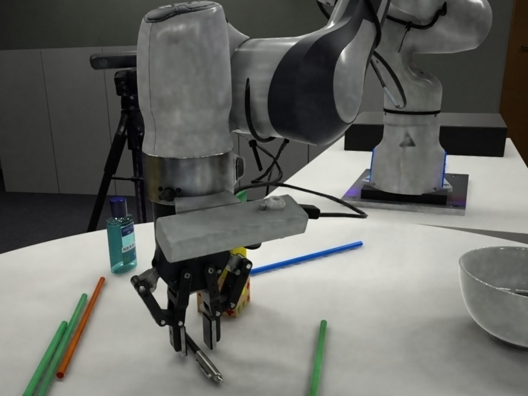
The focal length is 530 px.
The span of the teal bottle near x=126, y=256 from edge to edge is 0.043 m.
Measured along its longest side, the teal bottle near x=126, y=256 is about 0.087 m.
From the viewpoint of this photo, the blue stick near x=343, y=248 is 0.869 m away.
